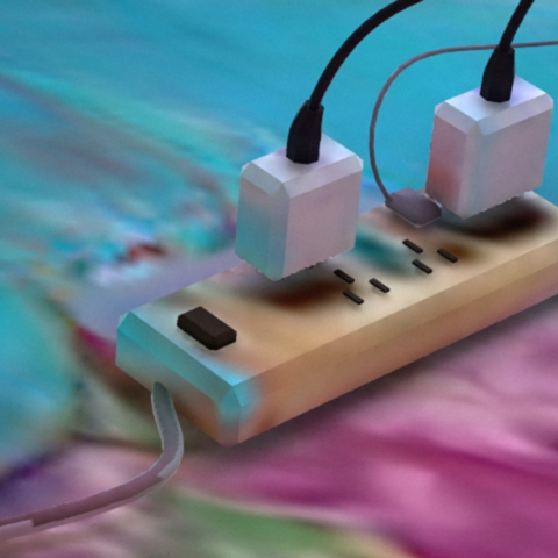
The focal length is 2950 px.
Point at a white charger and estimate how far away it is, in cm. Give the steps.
Position in the image: (307, 215)
Opposite edges: (238, 202), (357, 212)
Size in pixels = sqrt((357 - 238)^2 + (212 - 202)^2) = 119 px
True size: about 4.2 cm
Distance from the camera = focal length * true size / size in pixels = 2950 * 4.2 / 119 = 104.1 cm
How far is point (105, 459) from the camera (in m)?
0.943
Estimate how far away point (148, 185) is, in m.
1.056
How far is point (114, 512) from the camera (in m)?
0.920
